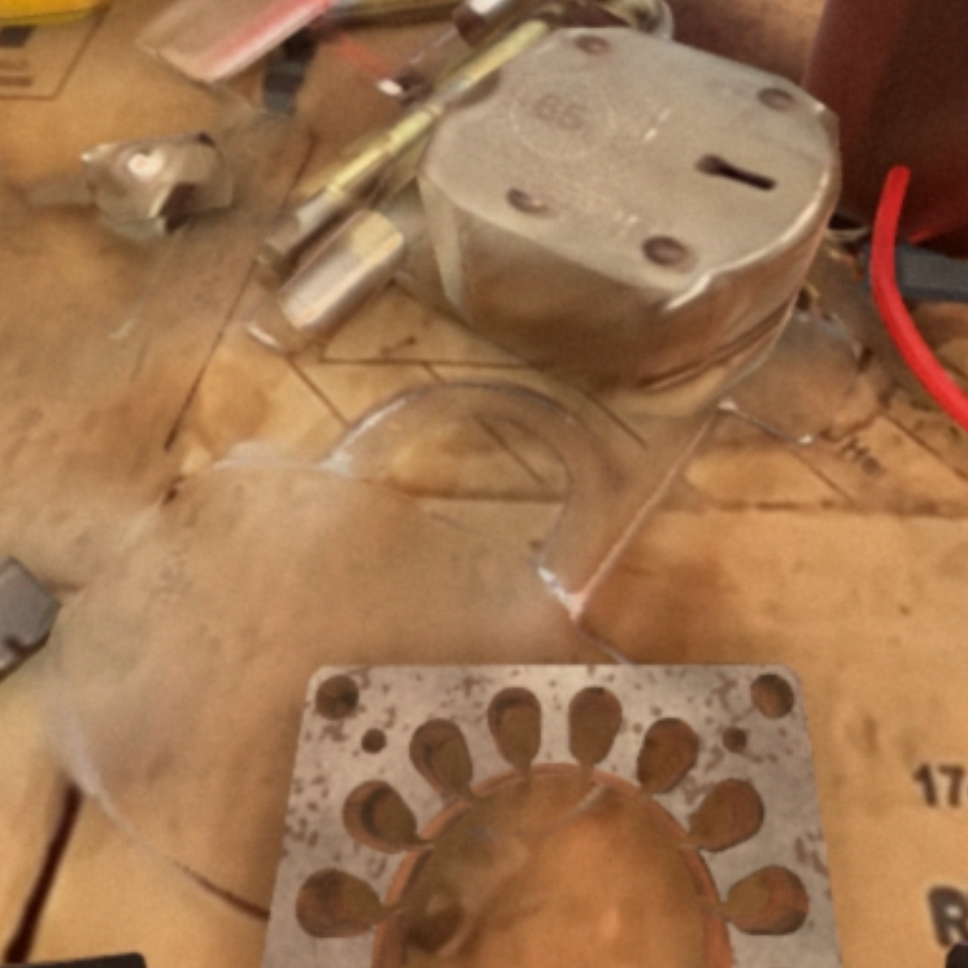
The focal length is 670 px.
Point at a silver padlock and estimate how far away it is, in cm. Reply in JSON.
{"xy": [612, 223], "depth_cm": 11.6}
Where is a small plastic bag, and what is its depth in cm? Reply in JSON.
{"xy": [243, 24], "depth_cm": 18.8}
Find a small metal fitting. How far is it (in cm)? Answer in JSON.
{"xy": [178, 168], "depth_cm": 15.5}
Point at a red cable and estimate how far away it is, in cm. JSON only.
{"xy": [936, 385], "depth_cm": 13.1}
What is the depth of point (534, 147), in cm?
12.5
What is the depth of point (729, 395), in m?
0.144
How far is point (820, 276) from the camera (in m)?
0.158
